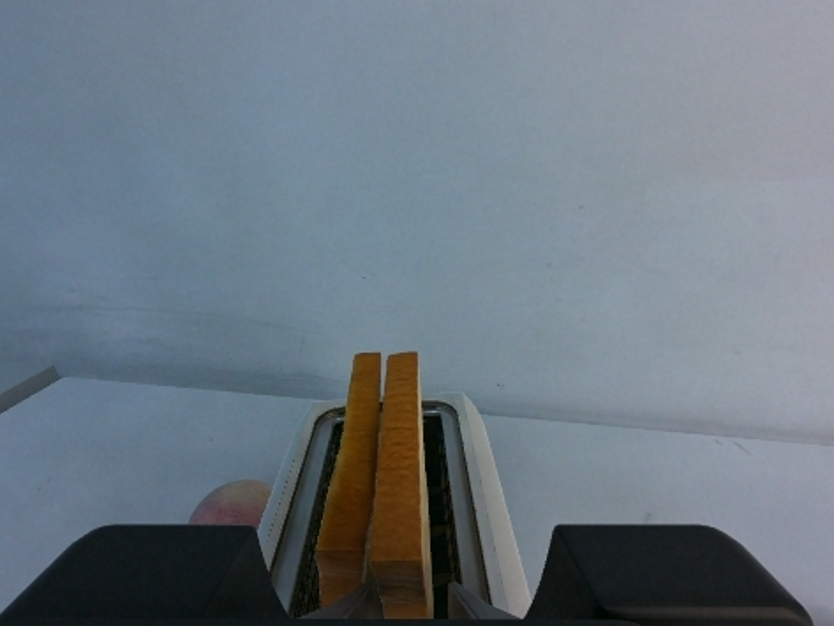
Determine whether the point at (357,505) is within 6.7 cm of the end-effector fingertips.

Yes.

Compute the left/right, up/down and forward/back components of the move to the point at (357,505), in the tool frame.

Left by 2.0 cm / up by 2.0 cm / forward by 1.8 cm.

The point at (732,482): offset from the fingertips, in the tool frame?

Right by 31.0 cm / down by 12.7 cm / forward by 22.0 cm.

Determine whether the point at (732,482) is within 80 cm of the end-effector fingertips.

Yes.

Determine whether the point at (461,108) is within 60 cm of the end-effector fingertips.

Yes.

